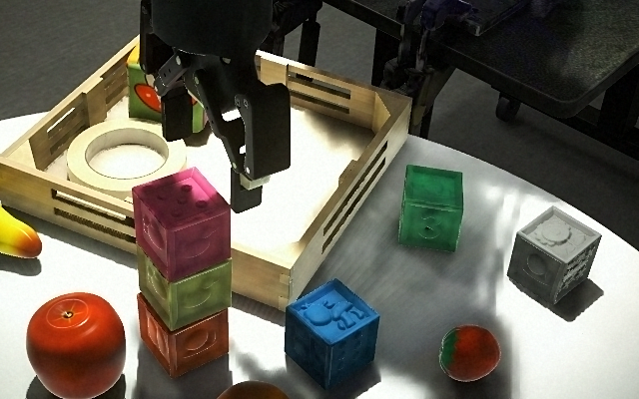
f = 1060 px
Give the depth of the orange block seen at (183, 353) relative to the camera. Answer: 832 millimetres.
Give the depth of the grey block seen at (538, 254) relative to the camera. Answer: 912 millimetres.
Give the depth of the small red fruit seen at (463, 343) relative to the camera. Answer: 829 millimetres.
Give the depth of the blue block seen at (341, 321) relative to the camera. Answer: 827 millimetres.
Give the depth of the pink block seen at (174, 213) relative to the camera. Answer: 749 millimetres.
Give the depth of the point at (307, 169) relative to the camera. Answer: 1039 millimetres.
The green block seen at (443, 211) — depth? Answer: 943 millimetres.
